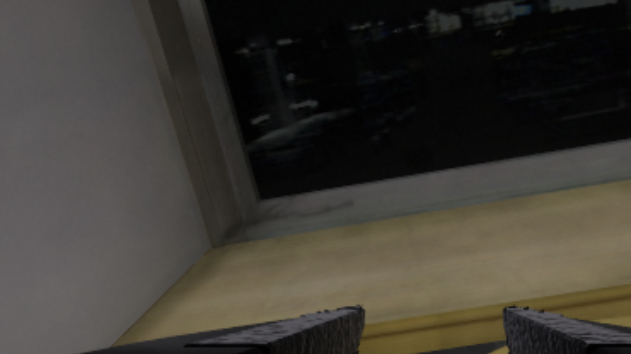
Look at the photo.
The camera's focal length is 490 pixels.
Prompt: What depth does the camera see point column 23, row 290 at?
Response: 112.4 centimeters or so.

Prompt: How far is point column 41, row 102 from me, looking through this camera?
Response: Approximately 122.8 centimeters.

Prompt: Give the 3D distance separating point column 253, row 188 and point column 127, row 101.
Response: Roughly 52.8 centimeters in a straight line.

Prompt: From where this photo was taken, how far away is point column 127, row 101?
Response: 149.3 centimeters.

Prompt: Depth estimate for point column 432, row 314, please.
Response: 102.2 centimeters from the camera.

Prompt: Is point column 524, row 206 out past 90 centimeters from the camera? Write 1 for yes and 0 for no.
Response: 1

